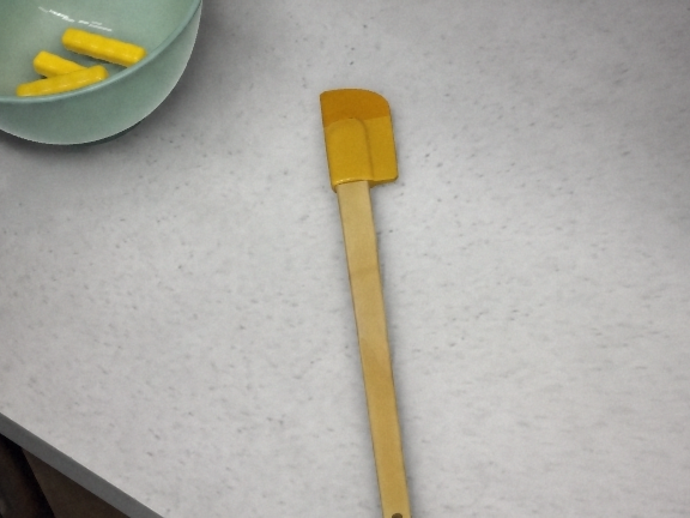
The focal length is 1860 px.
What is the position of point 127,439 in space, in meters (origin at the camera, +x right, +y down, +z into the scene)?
(-0.107, 0.089, 0.915)

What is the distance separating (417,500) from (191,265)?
0.19 metres

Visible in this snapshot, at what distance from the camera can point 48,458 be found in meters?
0.94

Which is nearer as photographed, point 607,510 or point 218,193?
point 607,510

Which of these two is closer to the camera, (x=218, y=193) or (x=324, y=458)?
(x=324, y=458)

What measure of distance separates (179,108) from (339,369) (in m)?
0.21

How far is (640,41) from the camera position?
103.2 cm

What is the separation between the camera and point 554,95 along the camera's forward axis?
3.334 ft

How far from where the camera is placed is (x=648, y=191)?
0.97 meters

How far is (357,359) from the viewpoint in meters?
0.93

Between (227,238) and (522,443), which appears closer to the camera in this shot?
(522,443)

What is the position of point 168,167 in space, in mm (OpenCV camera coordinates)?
(-97, -50, 1020)

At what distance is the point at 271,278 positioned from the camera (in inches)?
37.96

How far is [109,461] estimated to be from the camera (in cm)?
90.9

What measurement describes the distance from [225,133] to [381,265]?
0.13 metres

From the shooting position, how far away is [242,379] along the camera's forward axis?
3.045 ft

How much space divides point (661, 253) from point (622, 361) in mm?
68
